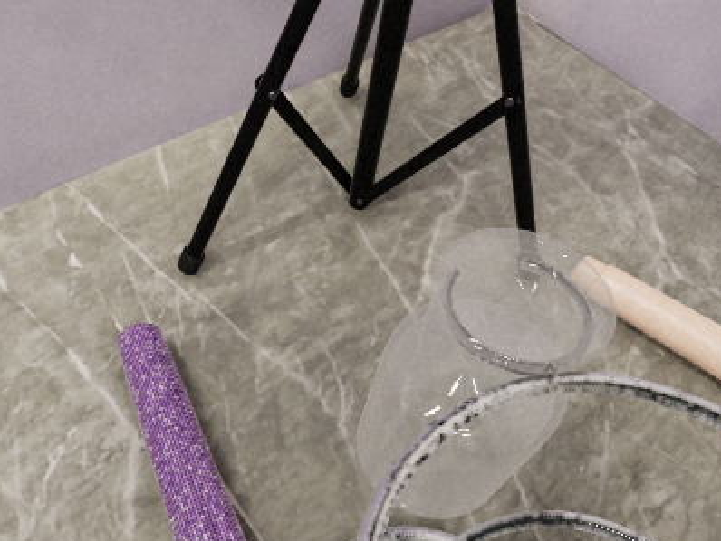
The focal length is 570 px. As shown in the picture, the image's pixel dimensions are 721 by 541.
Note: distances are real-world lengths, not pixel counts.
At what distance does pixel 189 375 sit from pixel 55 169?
0.241 meters

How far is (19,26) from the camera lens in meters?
0.413

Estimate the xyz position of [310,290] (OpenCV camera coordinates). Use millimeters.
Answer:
(-45, 20, 472)

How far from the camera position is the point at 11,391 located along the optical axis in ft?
1.230

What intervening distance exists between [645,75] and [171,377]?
67.1 centimetres

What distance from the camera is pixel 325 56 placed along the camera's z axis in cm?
64.3

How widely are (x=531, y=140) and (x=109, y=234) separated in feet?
1.379

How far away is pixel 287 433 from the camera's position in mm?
389

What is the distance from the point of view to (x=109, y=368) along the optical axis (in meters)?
0.399

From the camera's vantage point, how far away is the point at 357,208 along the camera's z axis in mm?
530

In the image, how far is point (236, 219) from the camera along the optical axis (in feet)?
1.674

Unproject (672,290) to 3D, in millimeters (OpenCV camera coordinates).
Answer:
(255, 24, 527)

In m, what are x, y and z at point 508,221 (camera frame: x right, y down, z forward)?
(0.126, -0.037, 0.554)

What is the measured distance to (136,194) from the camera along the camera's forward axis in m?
0.513

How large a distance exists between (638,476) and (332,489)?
0.700 ft

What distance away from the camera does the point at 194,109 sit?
1.859ft

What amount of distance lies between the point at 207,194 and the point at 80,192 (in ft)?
0.374

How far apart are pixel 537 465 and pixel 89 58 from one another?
0.459 m
